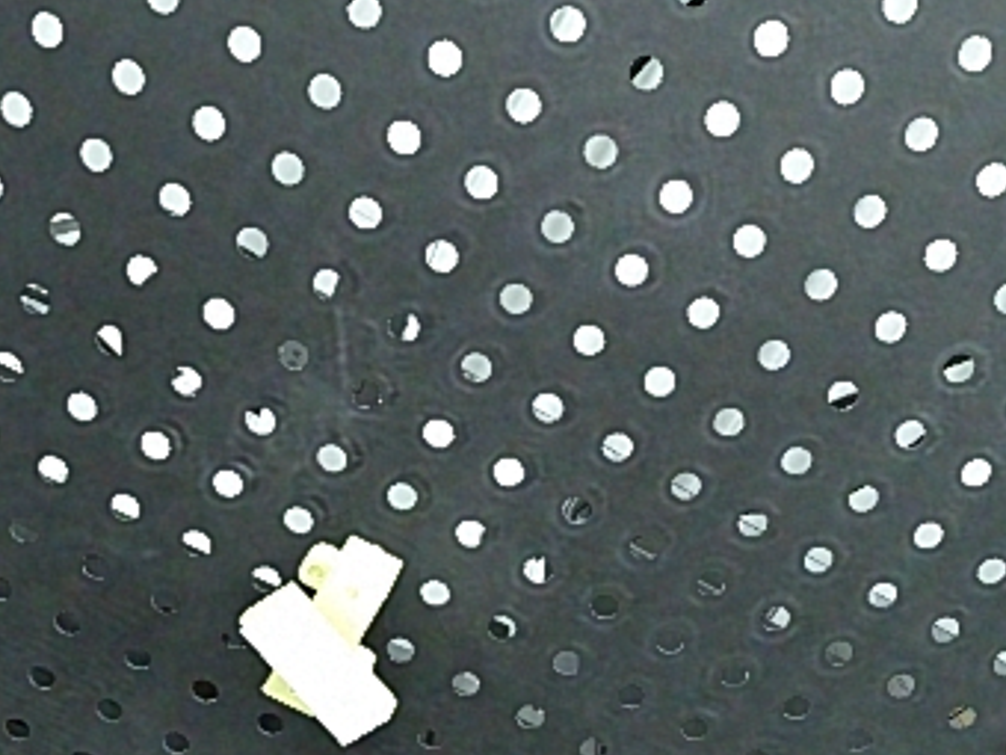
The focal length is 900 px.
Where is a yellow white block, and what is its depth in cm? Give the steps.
Location: (347, 715)
Edge pixels: (262, 601), (373, 727)
Apparent span = sqrt((373 - 262)**2 + (727 - 601)**2) = 168 px
Actual span ~ 3.3 cm
Distance = focal length * actual span / apparent span = 900 * 3.3 / 168 = 17.7 cm
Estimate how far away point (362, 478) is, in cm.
18.1
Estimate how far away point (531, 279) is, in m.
0.17
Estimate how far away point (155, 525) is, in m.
0.18
